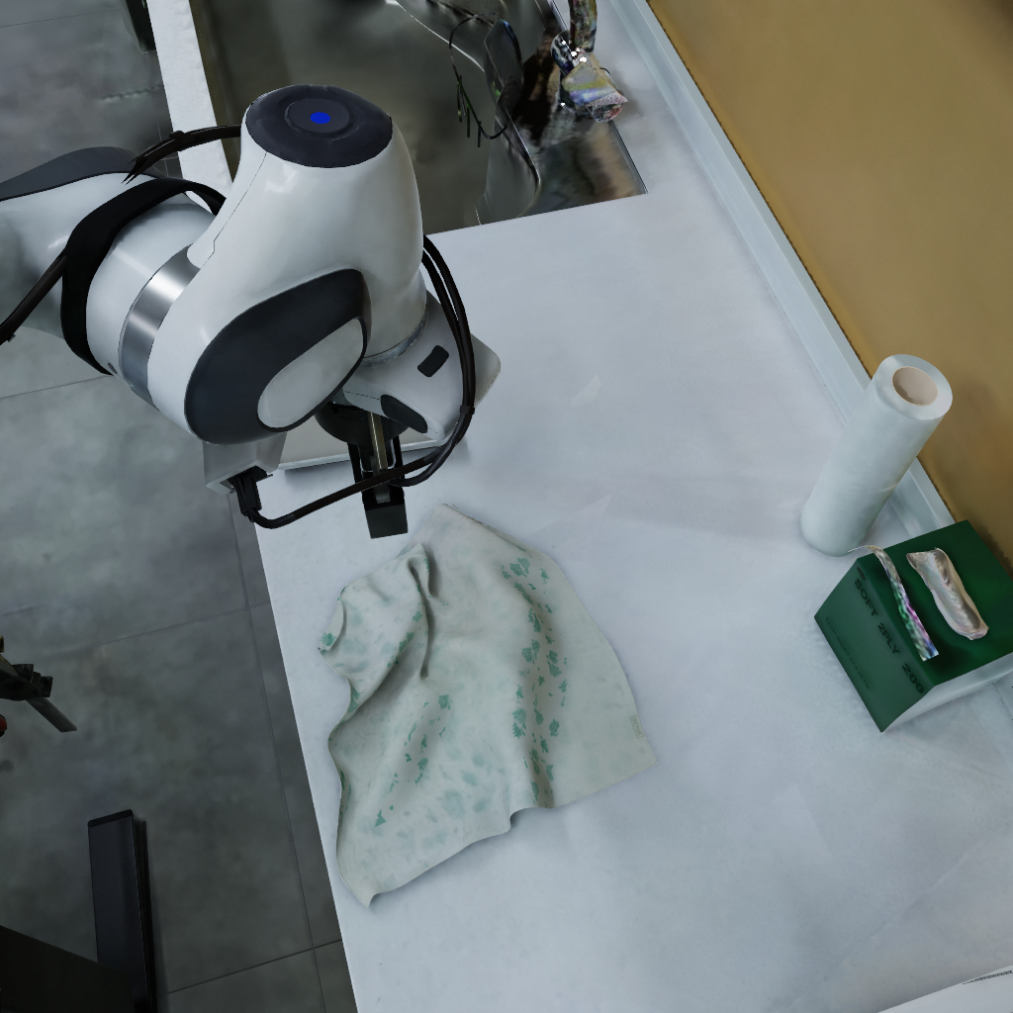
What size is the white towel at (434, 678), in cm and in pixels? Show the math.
True size ≈ 25.9 cm
Opposite edges: (379, 567), (509, 828)
Apparent size = √((509 - 379)² + (828 - 567)²) = 292 px
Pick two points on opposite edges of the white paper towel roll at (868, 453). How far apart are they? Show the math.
True size ≈ 6.1 cm
Opposite edges: (840, 435), (902, 476)
Apparent size = √((902 - 840)² + (476 - 435)²) = 74 px
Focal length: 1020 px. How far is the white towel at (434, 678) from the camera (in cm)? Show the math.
Depth = focal length · true size / apparent size = 1020 · 25.9 / 292 = 90.5 cm
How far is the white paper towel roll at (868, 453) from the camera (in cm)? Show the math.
Depth = focal length · true size / apparent size = 1020 · 6.1 / 74 = 84.1 cm
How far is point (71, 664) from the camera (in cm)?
177.3
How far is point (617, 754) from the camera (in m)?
0.86
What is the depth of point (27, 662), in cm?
177.2
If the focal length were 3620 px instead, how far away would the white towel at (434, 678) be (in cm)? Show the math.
Depth = focal length · true size / apparent size = 3620 · 25.9 / 292 = 321.1 cm
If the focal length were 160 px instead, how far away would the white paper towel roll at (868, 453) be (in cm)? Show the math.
Depth = focal length · true size / apparent size = 160 · 6.1 / 74 = 13.2 cm
